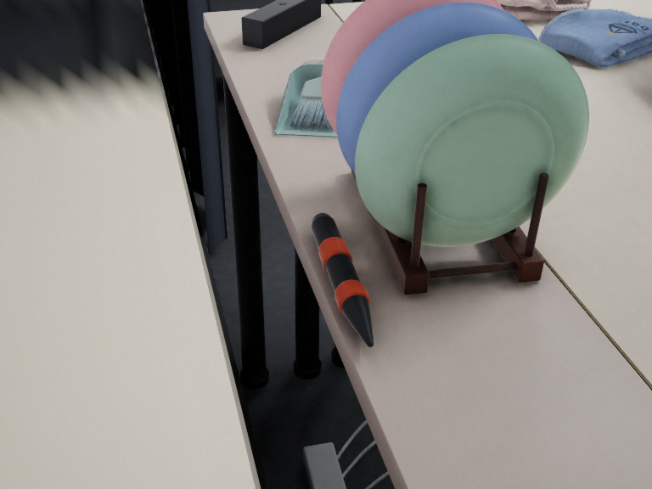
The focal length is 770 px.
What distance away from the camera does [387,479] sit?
1.44 metres

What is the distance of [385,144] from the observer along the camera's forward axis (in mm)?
590

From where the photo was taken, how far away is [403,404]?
54.8 cm

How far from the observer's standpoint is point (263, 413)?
156.9 cm

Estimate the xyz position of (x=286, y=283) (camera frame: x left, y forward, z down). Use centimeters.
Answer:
(9.9, 192.7, 9.7)

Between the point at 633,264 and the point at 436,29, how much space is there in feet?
0.90

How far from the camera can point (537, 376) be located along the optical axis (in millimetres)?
573

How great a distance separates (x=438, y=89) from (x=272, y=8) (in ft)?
2.08

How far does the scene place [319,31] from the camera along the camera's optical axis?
46.38 inches

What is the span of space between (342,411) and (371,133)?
107.4cm

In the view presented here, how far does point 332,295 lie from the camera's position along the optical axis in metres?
0.65

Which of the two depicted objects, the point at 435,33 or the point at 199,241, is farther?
the point at 199,241

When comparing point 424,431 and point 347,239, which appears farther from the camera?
point 347,239

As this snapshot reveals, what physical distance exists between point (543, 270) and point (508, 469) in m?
0.23

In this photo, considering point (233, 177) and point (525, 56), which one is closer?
point (525, 56)

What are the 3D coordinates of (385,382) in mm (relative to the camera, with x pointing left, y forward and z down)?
(-44, 566, 102)

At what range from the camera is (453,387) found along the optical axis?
0.56 meters
